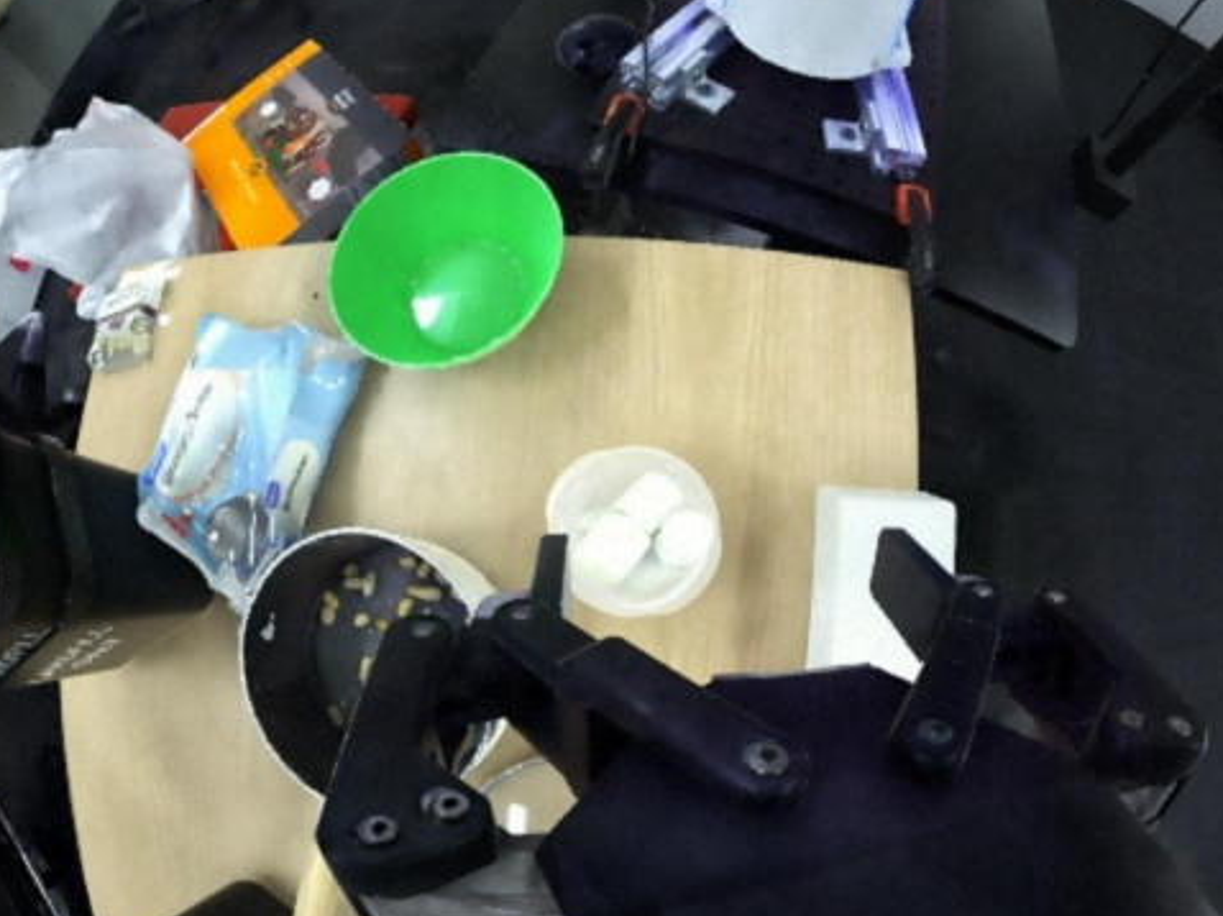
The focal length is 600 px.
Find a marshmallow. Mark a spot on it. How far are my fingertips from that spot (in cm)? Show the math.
Where the fingertips would meet: at (721, 542), depth ≈ 17.1 cm
Marshmallow: at (607, 561), depth ≈ 30.5 cm
Ahead = object depth - fingertip depth = 30.5 - 17.1 = 13.4 cm
Right of the fingertips ≈ -3.7 cm
Down from the fingertips ≈ 2.5 cm
Distance = √(ahead² + right² + down²) = √(13.4² + (-3.7)² + 2.5²) = 14.1 cm
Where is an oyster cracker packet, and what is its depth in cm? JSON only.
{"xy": [124, 326], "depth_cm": 40.3}
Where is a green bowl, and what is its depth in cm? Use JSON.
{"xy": [449, 257], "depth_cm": 40.9}
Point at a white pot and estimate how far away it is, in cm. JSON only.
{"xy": [277, 679], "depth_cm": 32.5}
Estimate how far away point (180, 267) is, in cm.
42.8
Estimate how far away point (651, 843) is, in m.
0.064
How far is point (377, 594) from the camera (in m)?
0.373
